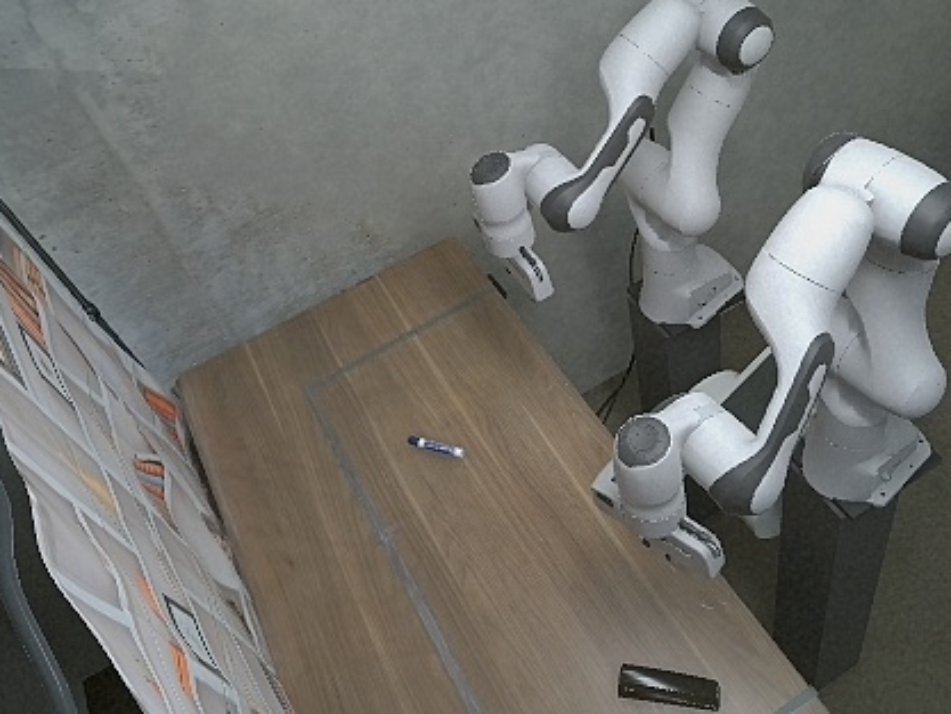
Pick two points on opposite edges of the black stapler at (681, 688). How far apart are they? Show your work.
Real span ~ 15.4 cm
Edge pixels: (618, 679), (720, 694)
Span in the image = sqrt((720 - 618)**2 + (694 - 679)**2) = 103 px
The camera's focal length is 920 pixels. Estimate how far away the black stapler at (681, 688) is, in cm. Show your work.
Distance = focal length * real span / span in the image = 920 * 15.4 / 103 = 137.6 cm
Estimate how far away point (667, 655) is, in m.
1.484
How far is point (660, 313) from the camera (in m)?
1.928
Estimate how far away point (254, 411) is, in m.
2.007
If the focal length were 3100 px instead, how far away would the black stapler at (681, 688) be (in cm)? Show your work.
Distance = focal length * real span / span in the image = 3100 * 15.4 / 103 = 463.5 cm
